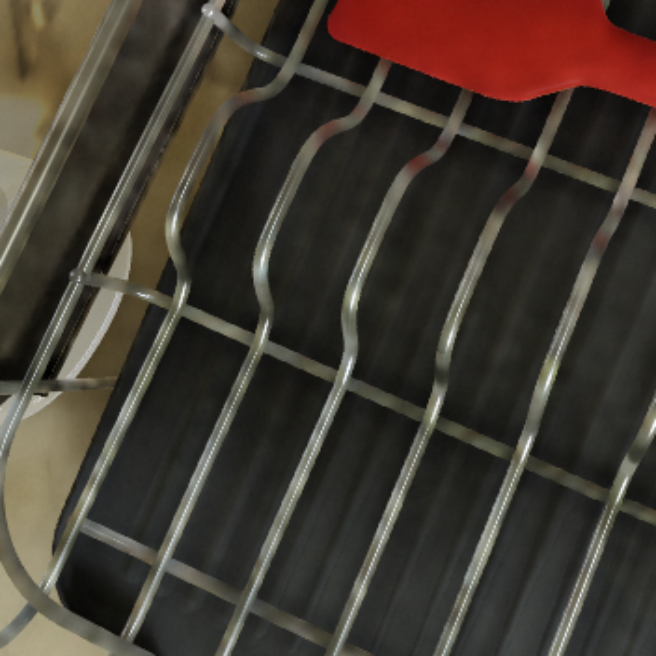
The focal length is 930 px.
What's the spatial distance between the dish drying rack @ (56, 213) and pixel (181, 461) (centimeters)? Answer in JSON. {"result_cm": 10.6}
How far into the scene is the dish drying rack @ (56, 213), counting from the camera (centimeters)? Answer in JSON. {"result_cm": 27.9}
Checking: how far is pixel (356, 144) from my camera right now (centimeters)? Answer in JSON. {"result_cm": 32.9}
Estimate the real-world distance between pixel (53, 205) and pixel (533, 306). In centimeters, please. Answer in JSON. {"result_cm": 15.3}
